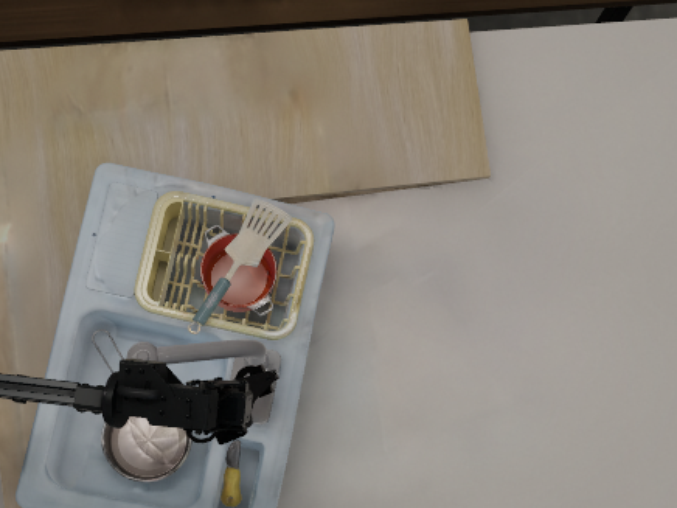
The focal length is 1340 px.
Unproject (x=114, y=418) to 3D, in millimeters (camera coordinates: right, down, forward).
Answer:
(-194, 143, 1184)

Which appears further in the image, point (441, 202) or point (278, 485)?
point (441, 202)

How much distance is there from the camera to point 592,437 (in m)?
1.631

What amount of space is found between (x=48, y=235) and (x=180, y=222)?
170 mm

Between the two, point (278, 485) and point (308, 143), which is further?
point (308, 143)

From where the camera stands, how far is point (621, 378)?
65.06 inches

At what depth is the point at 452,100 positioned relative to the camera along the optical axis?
1.710 metres

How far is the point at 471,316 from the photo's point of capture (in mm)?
1657

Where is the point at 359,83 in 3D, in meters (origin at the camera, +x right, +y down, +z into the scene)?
(0.028, -0.212, 1.706)

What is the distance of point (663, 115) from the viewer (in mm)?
1742

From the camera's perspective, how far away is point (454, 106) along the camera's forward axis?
67.26 inches

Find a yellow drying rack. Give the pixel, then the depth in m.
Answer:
[154,260], 1.545 m

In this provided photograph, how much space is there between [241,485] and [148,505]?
0.114 meters

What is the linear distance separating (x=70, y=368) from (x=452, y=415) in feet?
1.481

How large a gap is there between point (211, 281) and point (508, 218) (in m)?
0.382

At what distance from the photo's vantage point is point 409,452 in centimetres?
161.0

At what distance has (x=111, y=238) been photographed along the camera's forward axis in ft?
5.060

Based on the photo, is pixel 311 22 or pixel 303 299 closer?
pixel 303 299

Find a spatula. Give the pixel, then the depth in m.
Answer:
[250,240], 1.551 m
